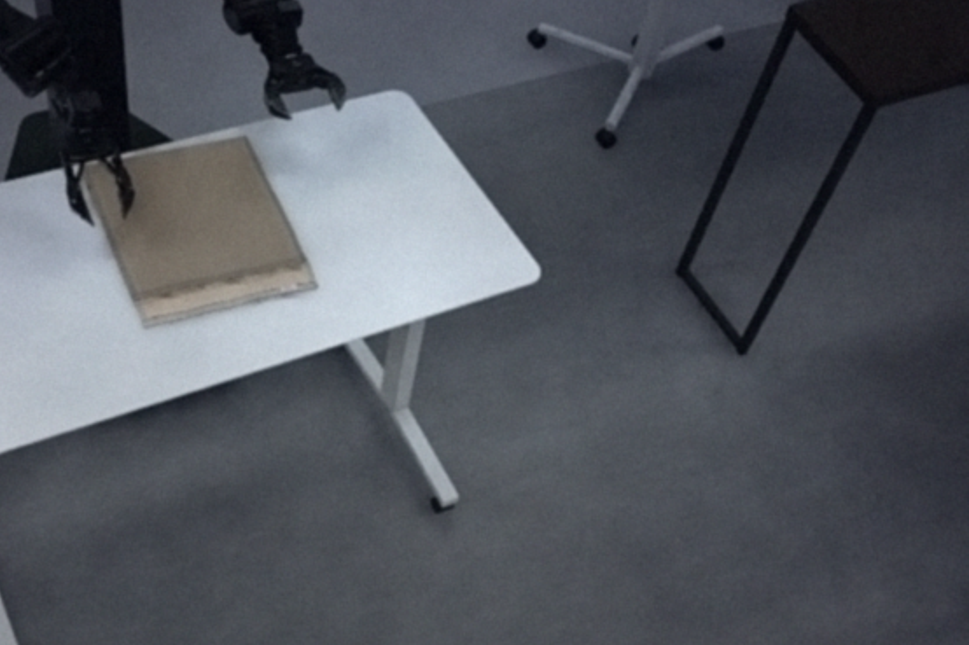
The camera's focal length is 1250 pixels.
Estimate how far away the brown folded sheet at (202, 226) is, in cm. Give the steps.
Real size ~ 33.5 cm
Edges: (110, 247), (282, 208)
Size in the image = sqrt((282 - 110)**2 + (247 - 208)**2) = 176 px
Distance = focal length * real size / size in the image = 1250 * 33.5 / 176 = 237.9 cm
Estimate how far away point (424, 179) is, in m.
2.51
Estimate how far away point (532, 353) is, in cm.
331.7
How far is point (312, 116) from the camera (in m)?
2.59
